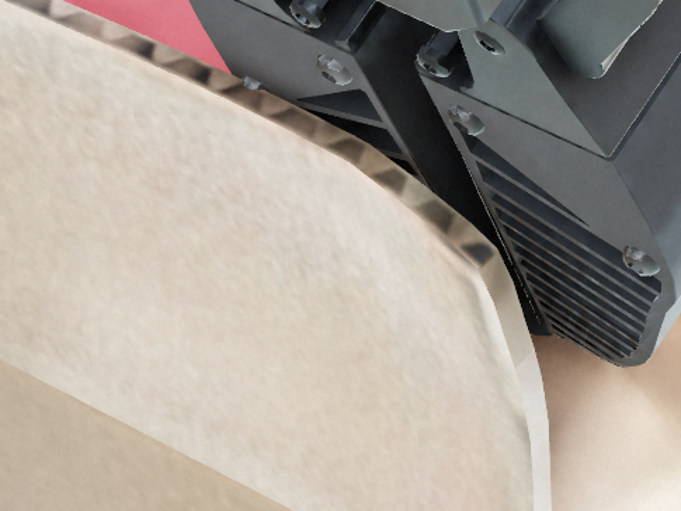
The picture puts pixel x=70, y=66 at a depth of 0.46 meters.
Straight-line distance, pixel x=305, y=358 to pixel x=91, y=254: 0.03 meters.
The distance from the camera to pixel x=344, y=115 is 0.44 meters.
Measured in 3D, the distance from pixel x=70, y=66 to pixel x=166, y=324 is 0.04 meters.
